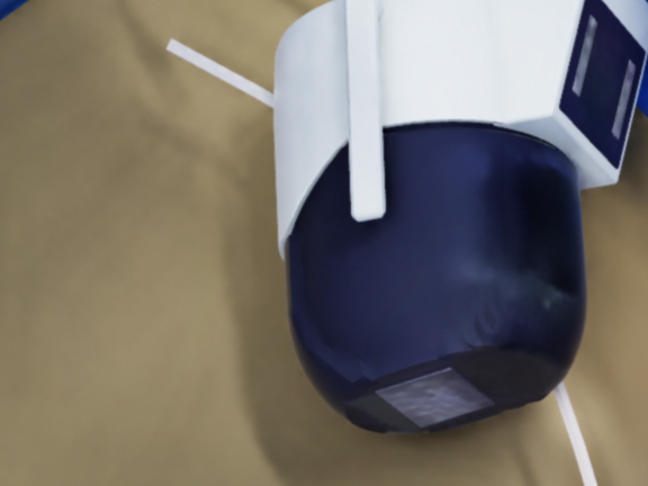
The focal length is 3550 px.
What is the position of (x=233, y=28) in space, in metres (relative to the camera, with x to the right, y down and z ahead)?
(-0.042, -0.099, 1.639)

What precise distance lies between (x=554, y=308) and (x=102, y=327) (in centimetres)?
21.0

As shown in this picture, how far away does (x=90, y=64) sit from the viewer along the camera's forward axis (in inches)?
63.65

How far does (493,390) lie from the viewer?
5.000ft

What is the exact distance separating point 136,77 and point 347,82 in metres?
0.153

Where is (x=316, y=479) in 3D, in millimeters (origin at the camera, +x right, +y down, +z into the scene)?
(-3, 104, 1562)

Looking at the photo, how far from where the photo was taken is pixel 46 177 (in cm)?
159.1

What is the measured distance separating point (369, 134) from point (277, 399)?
5.89 inches

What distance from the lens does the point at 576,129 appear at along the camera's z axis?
151.8cm

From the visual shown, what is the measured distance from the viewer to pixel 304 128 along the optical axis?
1521 millimetres

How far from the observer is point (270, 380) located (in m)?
1.575

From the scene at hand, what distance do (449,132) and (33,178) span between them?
20.7 centimetres

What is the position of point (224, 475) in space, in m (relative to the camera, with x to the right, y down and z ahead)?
(-0.044, 0.102, 1.554)

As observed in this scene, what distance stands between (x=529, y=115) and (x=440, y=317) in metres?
0.095

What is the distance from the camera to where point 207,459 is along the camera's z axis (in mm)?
1555

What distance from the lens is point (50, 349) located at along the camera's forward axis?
1559 millimetres

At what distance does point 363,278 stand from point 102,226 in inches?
6.14

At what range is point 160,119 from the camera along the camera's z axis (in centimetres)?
161.3
